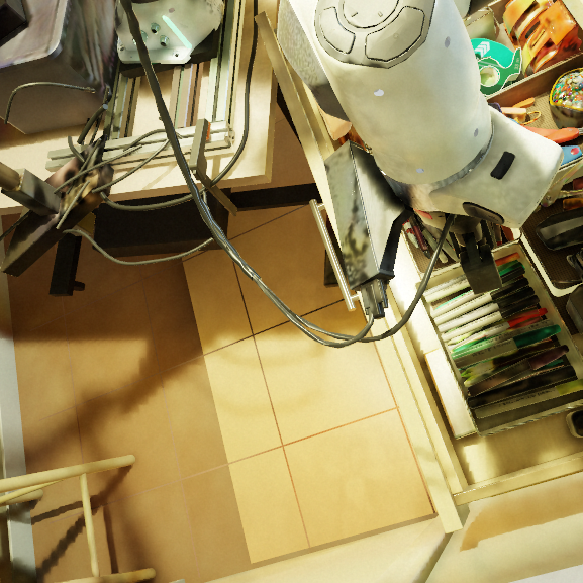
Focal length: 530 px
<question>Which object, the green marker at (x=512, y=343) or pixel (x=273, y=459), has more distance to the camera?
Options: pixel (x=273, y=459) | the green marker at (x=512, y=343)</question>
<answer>pixel (x=273, y=459)</answer>
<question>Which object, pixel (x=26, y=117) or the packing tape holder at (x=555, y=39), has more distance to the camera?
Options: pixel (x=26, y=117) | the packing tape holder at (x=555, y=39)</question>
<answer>pixel (x=26, y=117)</answer>
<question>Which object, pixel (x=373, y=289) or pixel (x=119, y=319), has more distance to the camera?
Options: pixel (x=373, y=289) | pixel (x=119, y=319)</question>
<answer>pixel (x=119, y=319)</answer>
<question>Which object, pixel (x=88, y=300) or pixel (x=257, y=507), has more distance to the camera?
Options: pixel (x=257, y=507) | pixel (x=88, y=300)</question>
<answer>pixel (x=88, y=300)</answer>
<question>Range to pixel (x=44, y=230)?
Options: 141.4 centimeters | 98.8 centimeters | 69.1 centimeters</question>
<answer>98.8 centimeters</answer>
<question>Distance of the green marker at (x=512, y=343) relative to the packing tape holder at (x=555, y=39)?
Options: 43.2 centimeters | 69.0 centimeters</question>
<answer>43.2 centimeters</answer>
